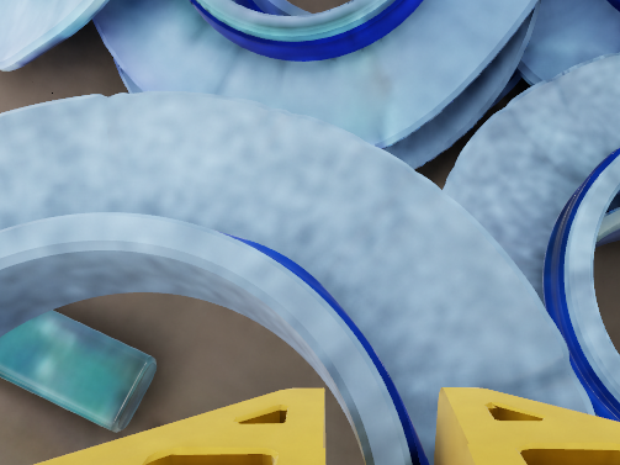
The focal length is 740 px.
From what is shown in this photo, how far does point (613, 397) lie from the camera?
0.501ft

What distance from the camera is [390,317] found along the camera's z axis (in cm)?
10.5

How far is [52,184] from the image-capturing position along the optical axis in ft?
0.380

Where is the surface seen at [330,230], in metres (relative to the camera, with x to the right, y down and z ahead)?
(0.003, 0.000, 0.110)

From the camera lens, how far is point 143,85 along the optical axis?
21.2cm

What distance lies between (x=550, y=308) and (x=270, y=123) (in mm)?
85

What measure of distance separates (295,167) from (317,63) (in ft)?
0.322

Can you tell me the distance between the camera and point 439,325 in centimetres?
10.4

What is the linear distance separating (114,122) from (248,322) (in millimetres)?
112

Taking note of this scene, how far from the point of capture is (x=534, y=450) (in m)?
0.062

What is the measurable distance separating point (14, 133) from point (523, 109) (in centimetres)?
12.1

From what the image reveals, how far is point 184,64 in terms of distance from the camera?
21.3 centimetres

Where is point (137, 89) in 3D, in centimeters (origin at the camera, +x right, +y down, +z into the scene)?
(-5.4, -4.4, 23.9)

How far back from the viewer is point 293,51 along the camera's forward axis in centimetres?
20.0

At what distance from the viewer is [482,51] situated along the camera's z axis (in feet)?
0.644

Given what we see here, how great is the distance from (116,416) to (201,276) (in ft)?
0.391

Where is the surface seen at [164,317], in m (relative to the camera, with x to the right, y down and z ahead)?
(-0.043, 0.026, 0.223)
